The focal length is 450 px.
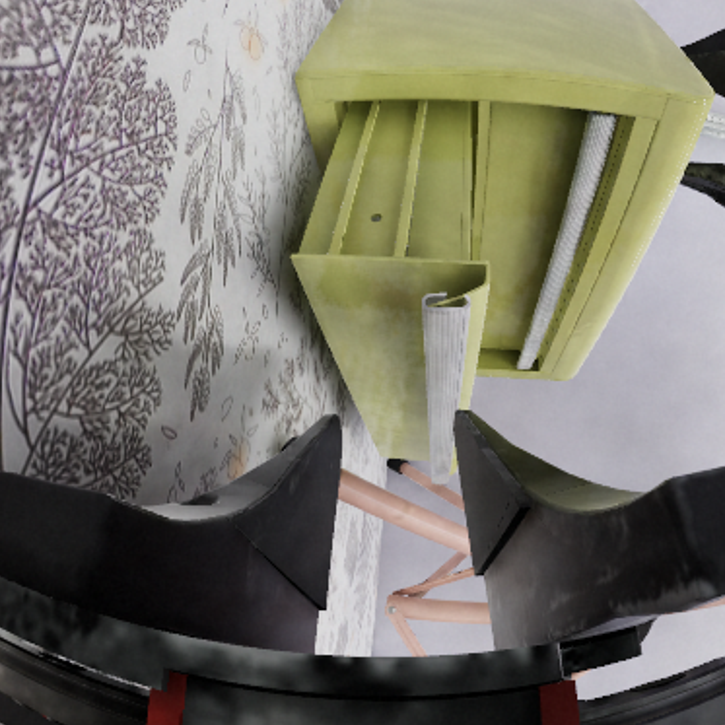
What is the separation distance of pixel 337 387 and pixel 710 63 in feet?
1.02

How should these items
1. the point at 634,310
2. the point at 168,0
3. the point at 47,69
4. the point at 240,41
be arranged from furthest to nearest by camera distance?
the point at 634,310, the point at 240,41, the point at 168,0, the point at 47,69

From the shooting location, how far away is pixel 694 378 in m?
0.47

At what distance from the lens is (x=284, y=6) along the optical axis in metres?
0.14

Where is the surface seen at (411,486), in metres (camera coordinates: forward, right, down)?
(0.537, 0.059, 0.155)

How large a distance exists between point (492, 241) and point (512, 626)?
0.22 metres

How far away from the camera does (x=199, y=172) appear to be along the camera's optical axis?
0.11 metres

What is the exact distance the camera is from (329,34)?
0.17 metres

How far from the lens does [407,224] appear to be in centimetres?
13.3

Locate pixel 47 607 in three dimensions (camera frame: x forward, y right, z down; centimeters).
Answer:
(2.8, -2.7, 2.1)

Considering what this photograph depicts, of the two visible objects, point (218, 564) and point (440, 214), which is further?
point (440, 214)

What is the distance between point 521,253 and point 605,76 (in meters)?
0.14

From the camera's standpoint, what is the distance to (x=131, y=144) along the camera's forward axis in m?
0.08

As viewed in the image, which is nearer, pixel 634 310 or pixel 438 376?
pixel 438 376

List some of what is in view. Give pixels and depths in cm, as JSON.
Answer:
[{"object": "yellow green drawer box", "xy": [483, 226], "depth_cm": 24.3}]

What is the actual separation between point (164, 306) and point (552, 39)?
0.623 ft

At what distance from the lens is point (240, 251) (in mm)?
140

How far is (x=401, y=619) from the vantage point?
0.32 meters
